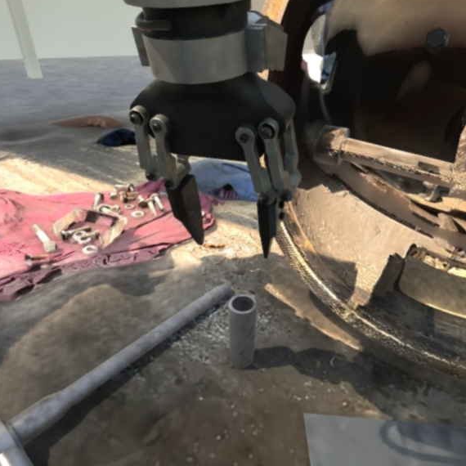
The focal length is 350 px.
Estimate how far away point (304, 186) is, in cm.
42.0
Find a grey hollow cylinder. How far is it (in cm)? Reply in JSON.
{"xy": [246, 342], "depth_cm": 34.1}
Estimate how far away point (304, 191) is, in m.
0.420
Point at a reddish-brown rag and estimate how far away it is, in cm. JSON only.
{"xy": [78, 123], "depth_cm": 113.6}
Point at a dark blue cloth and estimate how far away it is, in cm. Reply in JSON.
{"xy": [114, 138], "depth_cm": 94.5}
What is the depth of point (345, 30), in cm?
42.5
